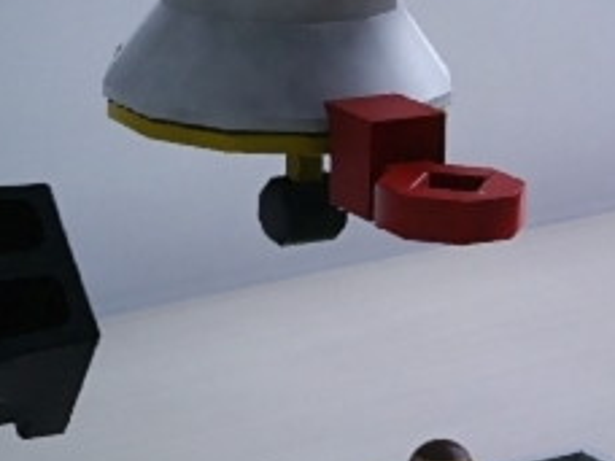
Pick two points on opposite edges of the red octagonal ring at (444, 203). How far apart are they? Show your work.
Real size ≈ 3.0 cm
Edges: (375, 197), (525, 211)
Size in pixels = √((525 − 375)² + (211 − 197)²) = 151 px
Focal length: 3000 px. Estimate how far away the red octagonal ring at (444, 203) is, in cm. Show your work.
Depth = focal length × real size ÷ size in pixels = 3000 × 3.0 ÷ 151 = 59.6 cm
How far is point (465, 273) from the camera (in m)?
1.060
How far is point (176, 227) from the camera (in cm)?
101.9
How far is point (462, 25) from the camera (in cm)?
108.0
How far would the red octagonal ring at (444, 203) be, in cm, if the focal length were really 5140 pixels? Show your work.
Depth = focal length × real size ÷ size in pixels = 5140 × 3.0 ÷ 151 = 102.1 cm
